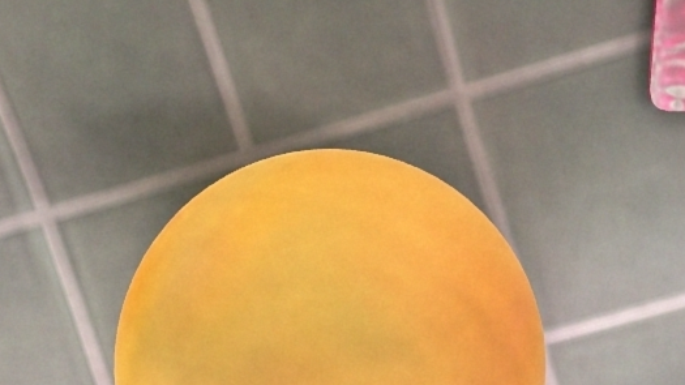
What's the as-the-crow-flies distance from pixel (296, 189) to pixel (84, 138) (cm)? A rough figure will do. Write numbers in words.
six centimetres
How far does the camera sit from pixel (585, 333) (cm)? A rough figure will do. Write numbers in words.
twenty-one centimetres
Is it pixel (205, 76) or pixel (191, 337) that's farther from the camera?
pixel (205, 76)
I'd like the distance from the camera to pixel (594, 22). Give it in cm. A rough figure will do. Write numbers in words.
twenty centimetres
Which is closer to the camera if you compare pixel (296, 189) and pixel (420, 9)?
pixel (296, 189)
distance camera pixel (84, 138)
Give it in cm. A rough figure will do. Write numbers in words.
twenty centimetres
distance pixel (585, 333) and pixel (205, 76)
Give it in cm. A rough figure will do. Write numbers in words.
eight centimetres
